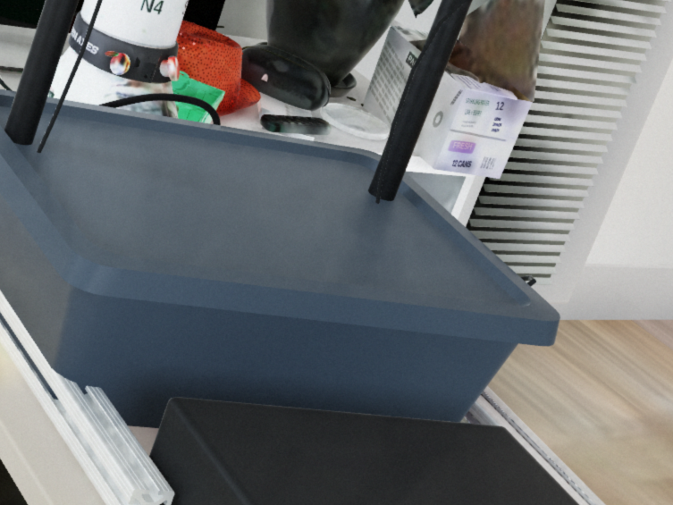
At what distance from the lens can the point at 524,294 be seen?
81.24 inches

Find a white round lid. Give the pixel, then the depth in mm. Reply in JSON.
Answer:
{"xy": [357, 126], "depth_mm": 3381}

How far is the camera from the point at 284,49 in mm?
3466

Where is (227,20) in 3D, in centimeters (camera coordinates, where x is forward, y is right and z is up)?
(374.3, -19.0, 40.6)

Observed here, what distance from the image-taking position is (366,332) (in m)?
1.95

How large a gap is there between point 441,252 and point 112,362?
0.41 m

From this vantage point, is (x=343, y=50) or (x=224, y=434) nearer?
(x=224, y=434)

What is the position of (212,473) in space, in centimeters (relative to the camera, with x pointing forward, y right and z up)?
(170.2, -9.9, -17.5)

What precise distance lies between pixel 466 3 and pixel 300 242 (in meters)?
0.32

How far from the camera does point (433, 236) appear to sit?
2162mm

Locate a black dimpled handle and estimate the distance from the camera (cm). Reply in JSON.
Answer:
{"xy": [323, 128], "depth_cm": 325.4}

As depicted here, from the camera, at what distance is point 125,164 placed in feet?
6.73

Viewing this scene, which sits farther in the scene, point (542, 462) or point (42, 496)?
point (542, 462)

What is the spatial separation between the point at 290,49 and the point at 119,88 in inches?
45.20

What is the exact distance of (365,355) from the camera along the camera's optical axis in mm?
1972

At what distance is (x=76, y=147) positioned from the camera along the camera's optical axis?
2.05m

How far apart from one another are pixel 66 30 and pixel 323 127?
130.3 centimetres

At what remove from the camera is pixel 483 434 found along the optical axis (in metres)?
1.92

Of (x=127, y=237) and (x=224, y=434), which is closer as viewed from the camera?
(x=224, y=434)
